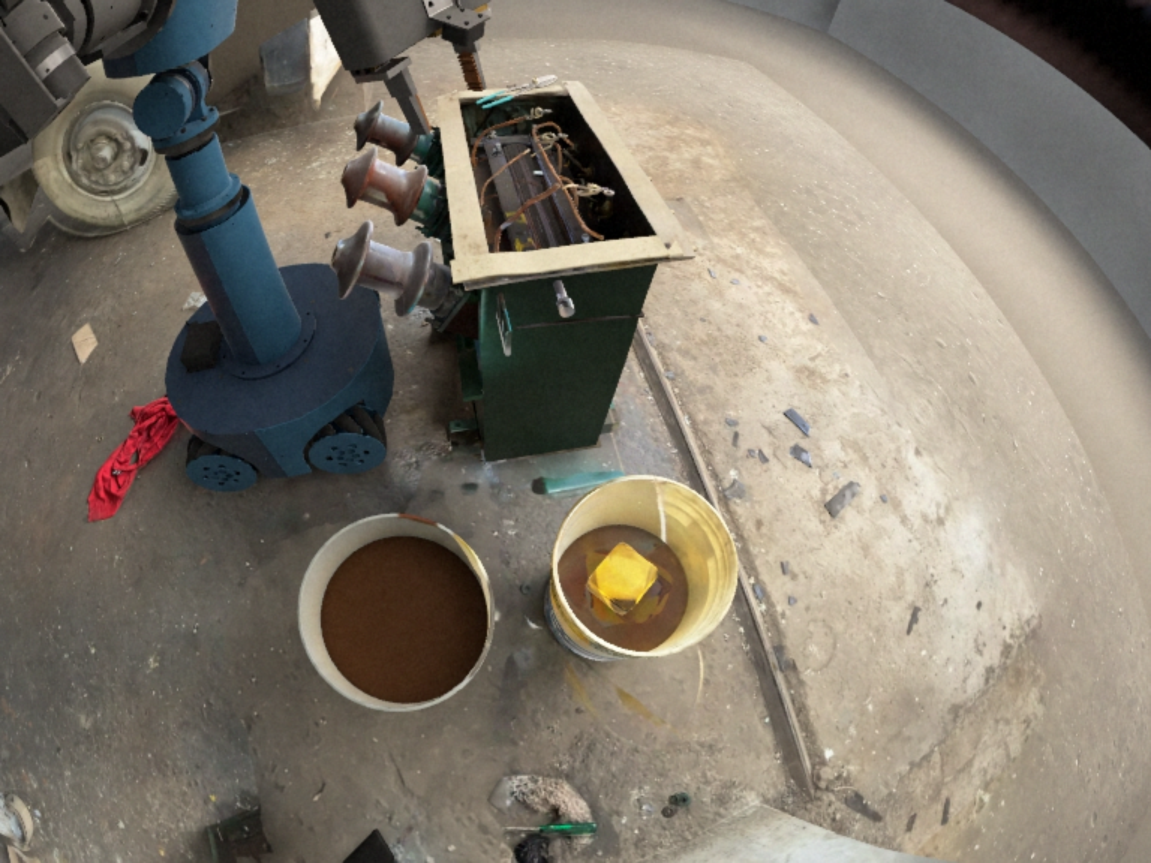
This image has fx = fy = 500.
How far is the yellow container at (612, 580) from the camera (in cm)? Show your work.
Physical size ≈ 11.1 cm
Edge pixels: (603, 602), (640, 555)
Apparent size = √((640 - 603)² + (602 - 555)²) = 60 px
Depth = focal length · physical size / apparent size = 500 · 11.1 / 60 = 92.5 cm
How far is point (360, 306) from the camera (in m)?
1.068
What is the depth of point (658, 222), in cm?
69.8
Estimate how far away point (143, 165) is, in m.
1.337
